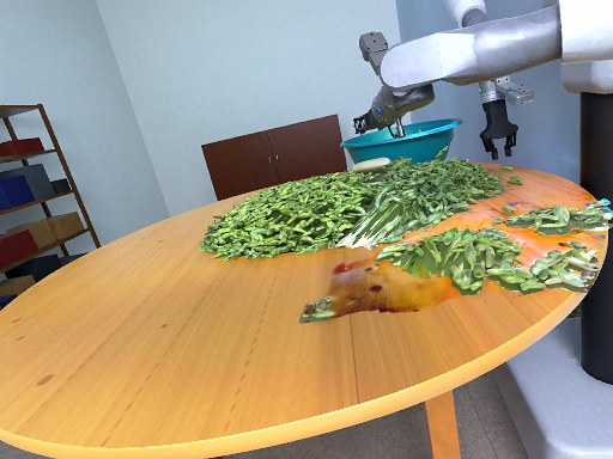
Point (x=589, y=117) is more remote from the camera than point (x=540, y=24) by 13 inches.
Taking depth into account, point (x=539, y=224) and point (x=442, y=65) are 13 inches apart.
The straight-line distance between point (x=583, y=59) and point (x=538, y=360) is 35 inches.
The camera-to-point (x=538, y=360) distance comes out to 39 inches.
